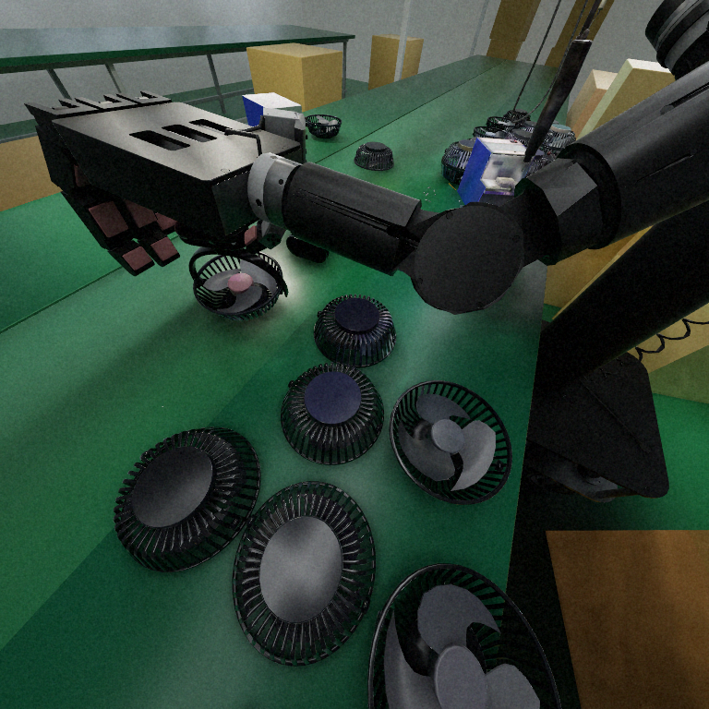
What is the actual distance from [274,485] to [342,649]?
0.16 m

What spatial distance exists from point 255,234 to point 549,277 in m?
1.82

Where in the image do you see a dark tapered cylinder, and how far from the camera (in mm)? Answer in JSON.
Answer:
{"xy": [572, 70], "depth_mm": 495}

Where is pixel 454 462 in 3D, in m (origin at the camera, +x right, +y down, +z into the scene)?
(0.128, 0.137, 0.317)

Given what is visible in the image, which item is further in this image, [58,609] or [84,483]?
[84,483]

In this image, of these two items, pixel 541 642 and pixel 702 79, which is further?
pixel 541 642

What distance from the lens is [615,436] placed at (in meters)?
0.72

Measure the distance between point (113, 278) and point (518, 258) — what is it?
2.171 ft

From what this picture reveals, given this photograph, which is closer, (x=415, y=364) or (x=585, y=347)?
(x=415, y=364)

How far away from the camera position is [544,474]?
2.583 feet

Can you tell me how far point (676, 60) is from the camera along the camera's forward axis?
506mm

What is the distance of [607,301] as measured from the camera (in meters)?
0.55

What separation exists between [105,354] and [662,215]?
0.63m

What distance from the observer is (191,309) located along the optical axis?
1.471 feet

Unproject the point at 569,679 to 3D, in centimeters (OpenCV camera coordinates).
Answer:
(62.5, 94.7, 72.2)

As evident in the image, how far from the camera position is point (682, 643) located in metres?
0.53

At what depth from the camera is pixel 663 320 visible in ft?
1.67

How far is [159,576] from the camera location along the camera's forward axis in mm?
248
